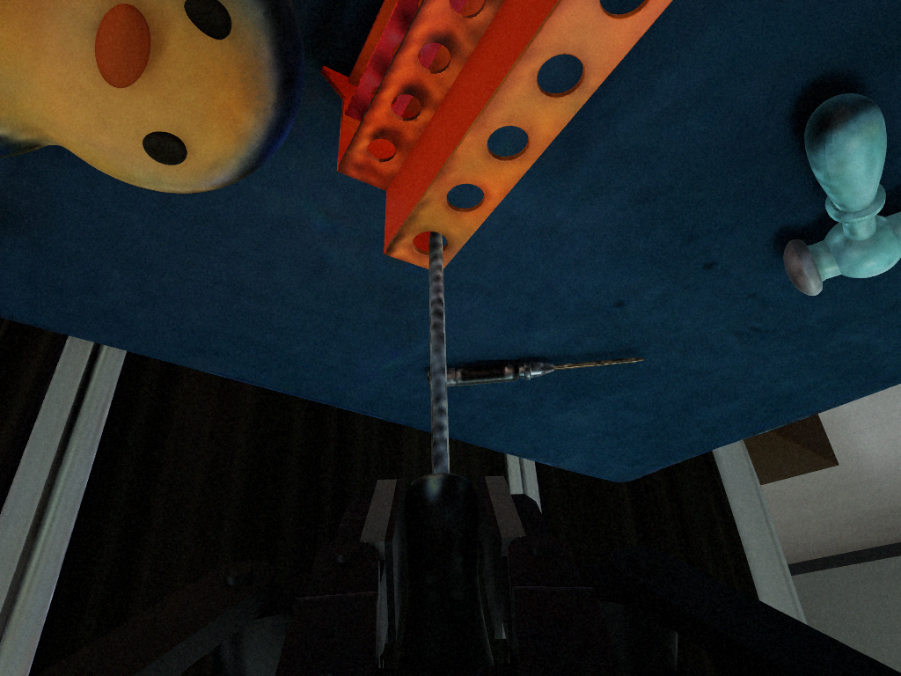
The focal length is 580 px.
(1) Give the vertical distance between the gripper's pointing direction and the light blue toy hammer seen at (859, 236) in the hand-mounted camera view. Roughly is fine.
Solution: Up by 0.08 m.
(2) Fingertips to the small screwdriver seen at (468, 374), what's the distance? Roughly is fine.
Solution: Approximately 0.31 m.
(3) How much do I need to move up or down, in my own frame, to center the gripper on the orange rack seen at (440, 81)? Roughly is fine.
Solution: Up by 0.13 m.
